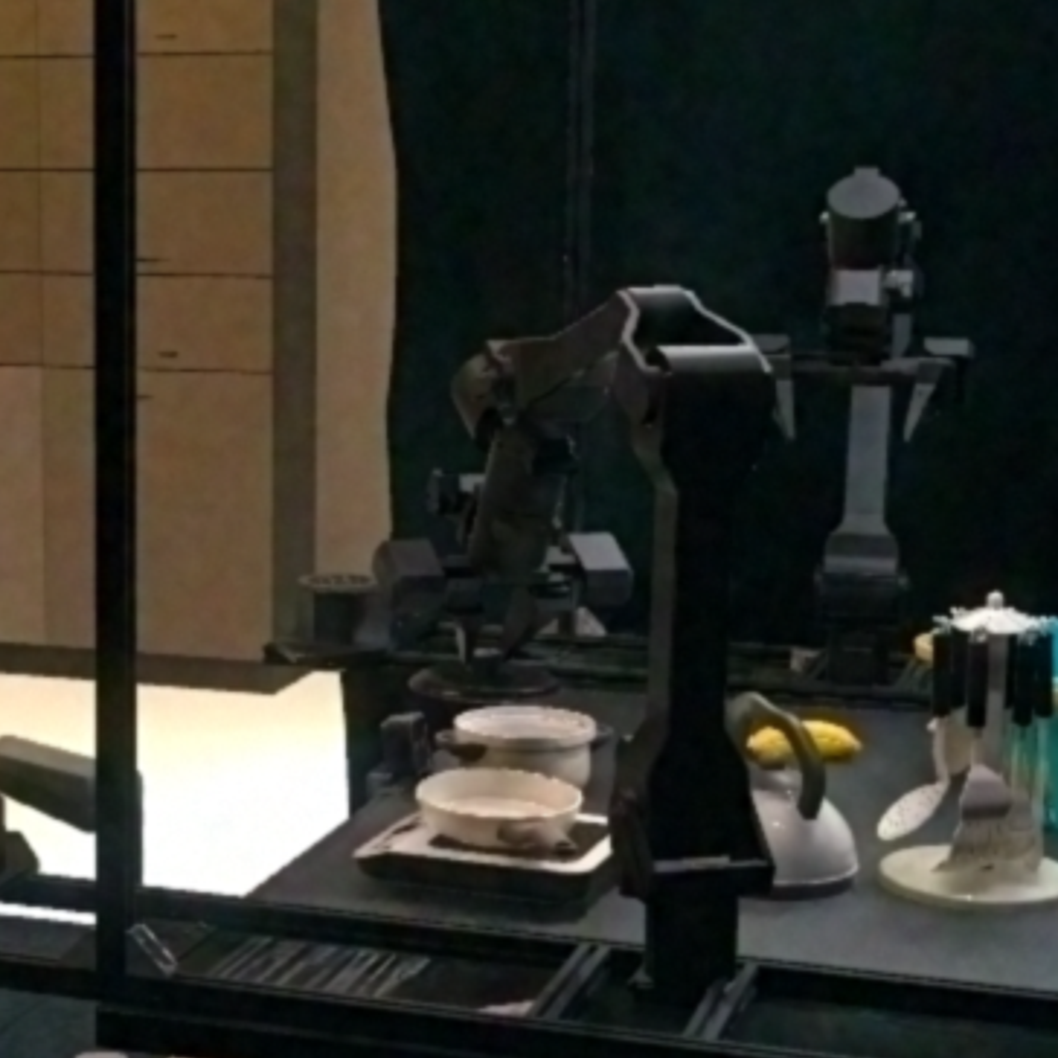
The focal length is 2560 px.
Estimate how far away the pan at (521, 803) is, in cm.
184.4
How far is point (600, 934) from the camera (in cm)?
172.5
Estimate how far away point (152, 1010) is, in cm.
158.4
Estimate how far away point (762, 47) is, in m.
2.52
